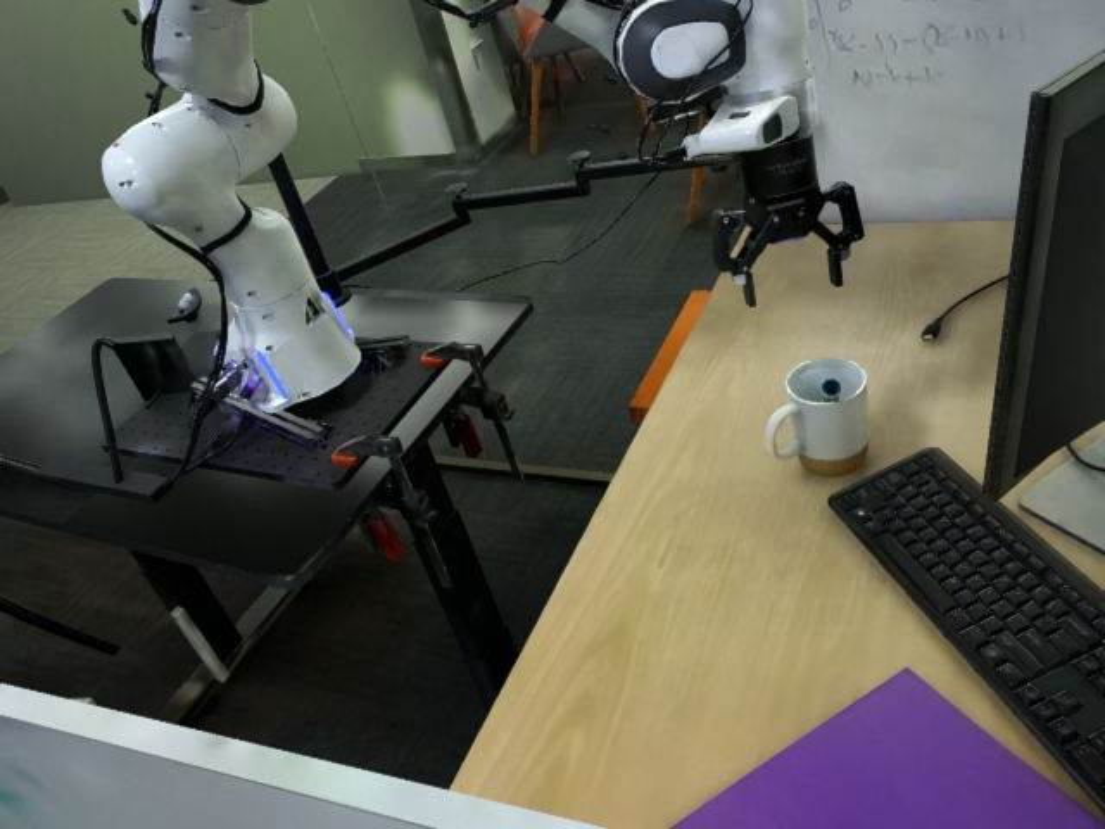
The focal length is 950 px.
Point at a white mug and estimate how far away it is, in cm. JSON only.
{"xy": [822, 430], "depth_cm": 105.8}
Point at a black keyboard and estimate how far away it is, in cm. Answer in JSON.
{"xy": [1048, 684], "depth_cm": 81.5}
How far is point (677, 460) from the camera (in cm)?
119.4
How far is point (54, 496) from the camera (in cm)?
132.7
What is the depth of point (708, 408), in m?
1.263
